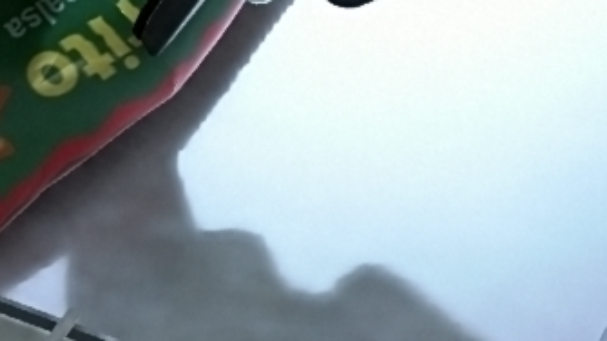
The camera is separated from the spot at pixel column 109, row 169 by 51 centimeters.
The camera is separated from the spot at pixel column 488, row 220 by 49 centimeters.
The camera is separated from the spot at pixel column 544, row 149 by 50 centimeters.
